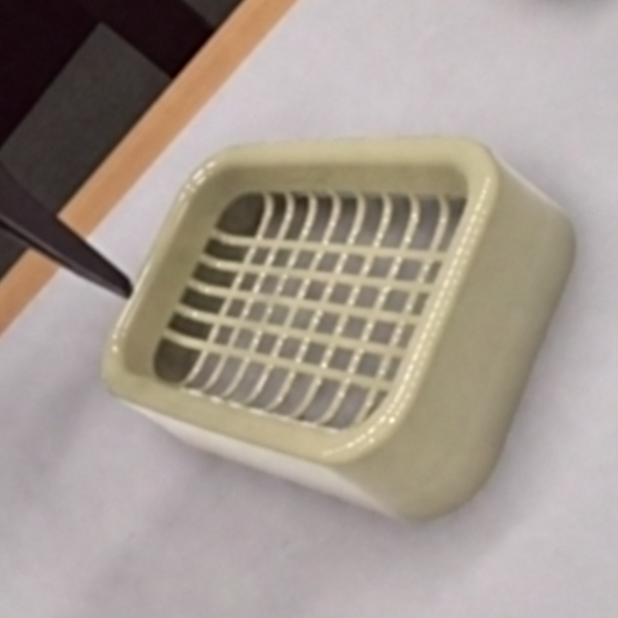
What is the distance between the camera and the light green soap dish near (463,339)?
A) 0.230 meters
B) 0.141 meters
A
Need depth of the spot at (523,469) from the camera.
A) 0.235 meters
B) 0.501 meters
A
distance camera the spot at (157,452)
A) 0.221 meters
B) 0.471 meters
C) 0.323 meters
C
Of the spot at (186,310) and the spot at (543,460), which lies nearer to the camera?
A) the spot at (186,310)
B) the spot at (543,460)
B
